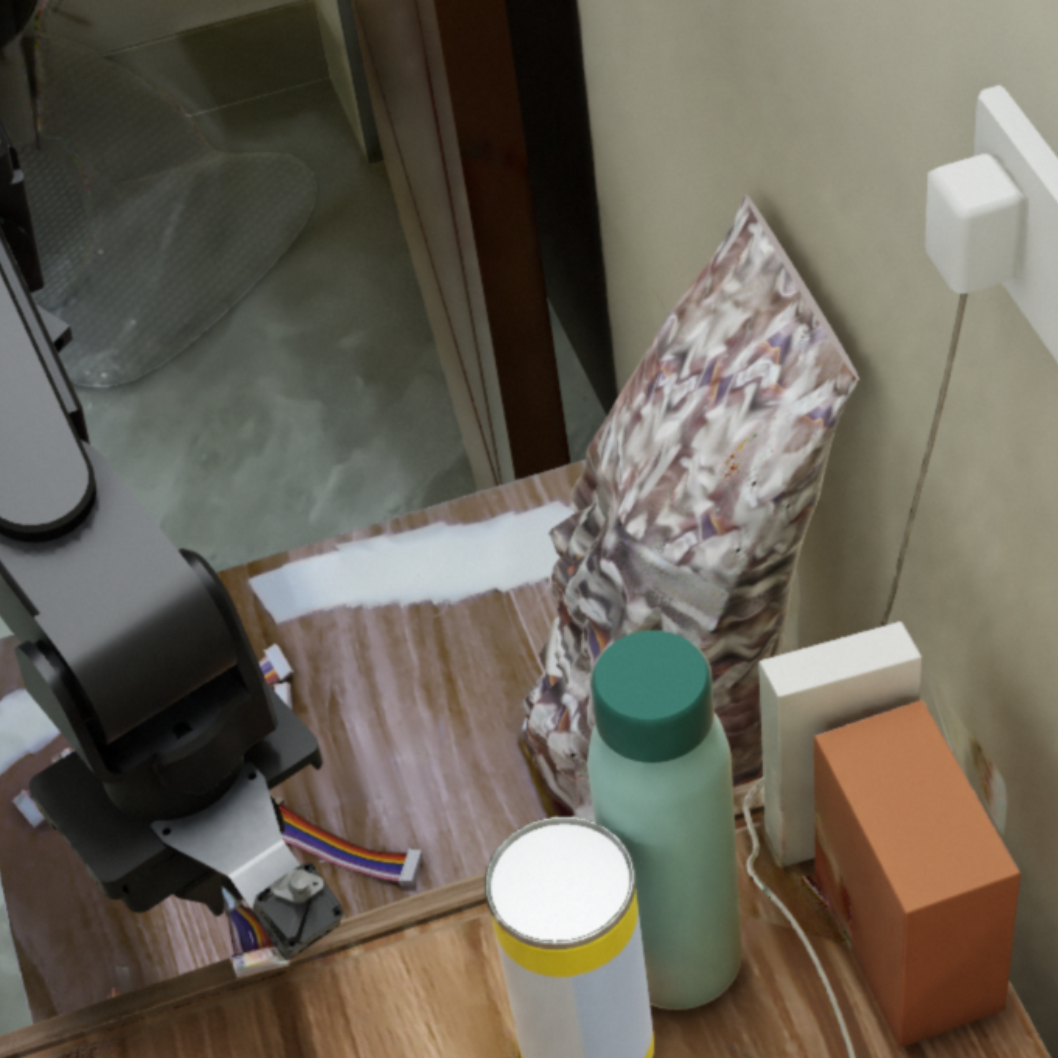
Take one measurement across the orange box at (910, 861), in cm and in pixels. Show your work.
Physical span ~ 14.2 cm
Endpoints: (844, 725), (986, 1015)
Span in pixels = sqrt((986 - 844)**2 + (1015 - 725)**2) = 323 px
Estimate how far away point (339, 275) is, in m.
2.564
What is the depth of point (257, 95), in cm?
277.8
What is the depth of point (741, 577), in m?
1.122
